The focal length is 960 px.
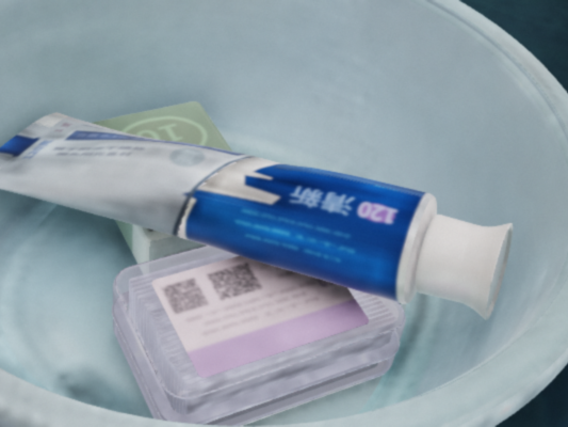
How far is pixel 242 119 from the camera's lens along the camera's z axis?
43.5 cm

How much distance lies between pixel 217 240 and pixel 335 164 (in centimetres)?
11.0

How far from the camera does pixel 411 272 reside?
31.2cm

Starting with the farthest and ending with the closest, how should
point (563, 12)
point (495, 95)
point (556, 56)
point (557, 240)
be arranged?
point (563, 12) → point (556, 56) → point (495, 95) → point (557, 240)

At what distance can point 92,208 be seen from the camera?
13.53 inches

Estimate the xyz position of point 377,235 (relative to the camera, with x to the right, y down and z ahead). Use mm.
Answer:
(30, 7, 310)

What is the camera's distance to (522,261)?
0.333 meters

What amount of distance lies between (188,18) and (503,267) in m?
0.179

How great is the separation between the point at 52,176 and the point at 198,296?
0.237ft

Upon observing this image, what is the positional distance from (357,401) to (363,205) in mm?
74

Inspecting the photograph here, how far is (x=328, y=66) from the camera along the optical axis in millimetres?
419

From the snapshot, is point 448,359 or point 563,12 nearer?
point 448,359

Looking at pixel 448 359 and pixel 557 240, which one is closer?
pixel 557 240

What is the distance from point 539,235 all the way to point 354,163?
0.116m

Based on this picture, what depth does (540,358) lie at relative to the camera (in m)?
0.258

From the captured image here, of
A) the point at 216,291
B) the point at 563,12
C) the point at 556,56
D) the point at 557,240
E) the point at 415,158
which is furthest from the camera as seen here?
the point at 563,12

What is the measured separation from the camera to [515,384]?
251 millimetres

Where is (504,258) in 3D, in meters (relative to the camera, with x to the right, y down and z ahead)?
(0.075, 0.015, 0.327)

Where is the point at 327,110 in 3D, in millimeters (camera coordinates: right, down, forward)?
(19, -46, 426)

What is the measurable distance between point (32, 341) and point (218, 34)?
16.0 centimetres

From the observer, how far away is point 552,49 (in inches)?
20.92

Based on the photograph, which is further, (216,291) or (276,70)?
(276,70)

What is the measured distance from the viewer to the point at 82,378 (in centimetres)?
33.3
